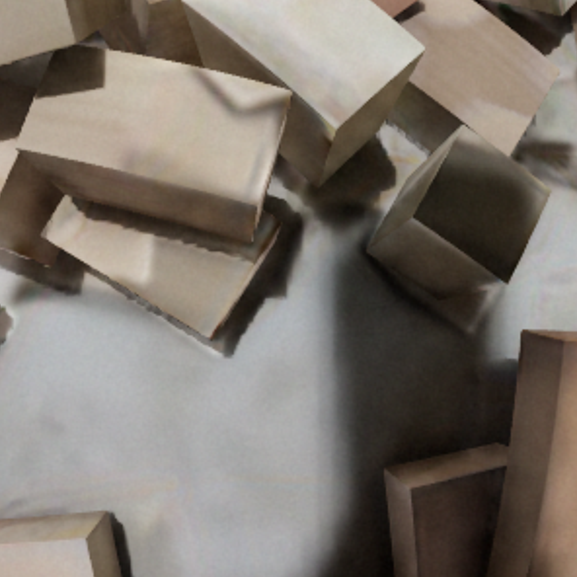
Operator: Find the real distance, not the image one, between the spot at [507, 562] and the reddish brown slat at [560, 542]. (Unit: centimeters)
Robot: I'd say 0.9cm.
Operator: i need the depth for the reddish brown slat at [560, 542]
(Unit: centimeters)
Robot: About 6.1cm.
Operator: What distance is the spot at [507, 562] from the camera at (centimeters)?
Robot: About 6.6cm from the camera.
